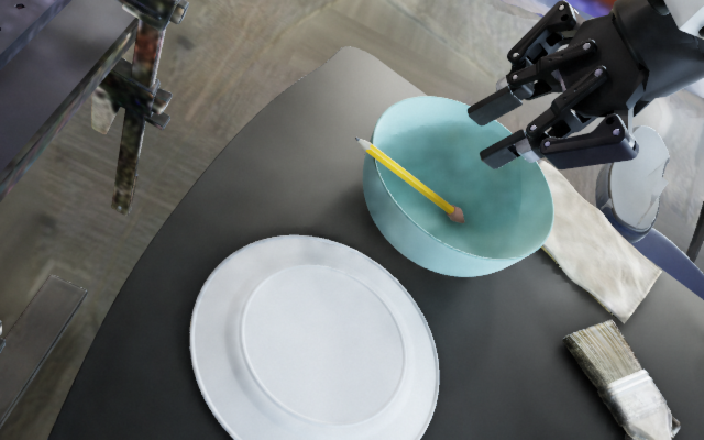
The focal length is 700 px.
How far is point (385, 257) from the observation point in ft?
1.92

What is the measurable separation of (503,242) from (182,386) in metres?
0.31

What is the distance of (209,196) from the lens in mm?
551

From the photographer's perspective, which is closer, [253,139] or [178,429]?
[178,429]

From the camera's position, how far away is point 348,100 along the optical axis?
26.87 inches

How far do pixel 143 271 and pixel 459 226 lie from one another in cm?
28.7

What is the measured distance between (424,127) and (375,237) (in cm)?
12.2

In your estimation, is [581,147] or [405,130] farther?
[405,130]

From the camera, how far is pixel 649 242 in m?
1.08

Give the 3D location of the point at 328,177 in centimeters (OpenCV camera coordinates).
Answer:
(-2.1, -3.7, 61.3)

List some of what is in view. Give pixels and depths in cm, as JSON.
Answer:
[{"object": "paintbrush", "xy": [612, 381], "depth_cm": 58.8}, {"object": "yellow pencil", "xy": [433, 197], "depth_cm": 60.0}, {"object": "beige cloth", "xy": [571, 232], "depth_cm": 69.2}, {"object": "white plate", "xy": [283, 344], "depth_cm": 48.6}]

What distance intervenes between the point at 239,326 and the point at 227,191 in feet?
0.41

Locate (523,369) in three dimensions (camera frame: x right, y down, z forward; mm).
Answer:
(141, 123, 574)

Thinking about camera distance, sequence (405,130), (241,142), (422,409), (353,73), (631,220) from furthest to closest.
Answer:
(631,220) > (353,73) > (405,130) > (241,142) > (422,409)

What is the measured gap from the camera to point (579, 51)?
49.2 centimetres

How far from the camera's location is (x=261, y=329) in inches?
19.15

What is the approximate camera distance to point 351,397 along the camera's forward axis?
483mm

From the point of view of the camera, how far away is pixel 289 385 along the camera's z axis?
470mm
